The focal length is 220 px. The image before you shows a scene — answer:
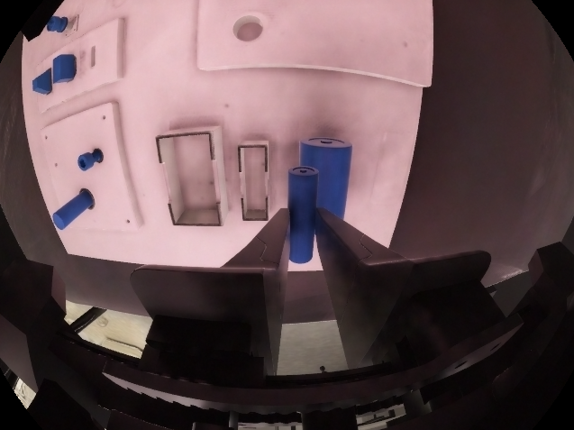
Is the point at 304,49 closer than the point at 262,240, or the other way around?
the point at 262,240

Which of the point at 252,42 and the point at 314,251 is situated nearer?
the point at 252,42

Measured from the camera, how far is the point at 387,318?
0.046 meters

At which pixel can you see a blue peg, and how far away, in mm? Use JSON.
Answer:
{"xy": [67, 215], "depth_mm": 117}

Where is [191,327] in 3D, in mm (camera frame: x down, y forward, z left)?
(24, 41, 20)

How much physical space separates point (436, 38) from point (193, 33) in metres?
0.177

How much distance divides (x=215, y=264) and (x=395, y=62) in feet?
0.702

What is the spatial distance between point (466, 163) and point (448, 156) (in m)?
0.027

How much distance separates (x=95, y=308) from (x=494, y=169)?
755 mm

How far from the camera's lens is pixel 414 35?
0.309ft

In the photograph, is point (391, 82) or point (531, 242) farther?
point (531, 242)

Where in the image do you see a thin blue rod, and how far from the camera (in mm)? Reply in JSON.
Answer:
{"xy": [303, 179], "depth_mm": 94}

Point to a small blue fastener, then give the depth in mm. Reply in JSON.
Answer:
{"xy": [82, 161], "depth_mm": 115}

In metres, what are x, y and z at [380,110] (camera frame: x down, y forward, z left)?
(-0.072, 0.134, -0.065)

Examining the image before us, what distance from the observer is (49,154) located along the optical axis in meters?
0.121

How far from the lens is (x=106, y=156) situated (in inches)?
5.17

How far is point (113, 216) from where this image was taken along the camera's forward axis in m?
0.158

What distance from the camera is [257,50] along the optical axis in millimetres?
103

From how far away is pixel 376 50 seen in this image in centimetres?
10.2

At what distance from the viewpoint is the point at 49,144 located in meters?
0.117
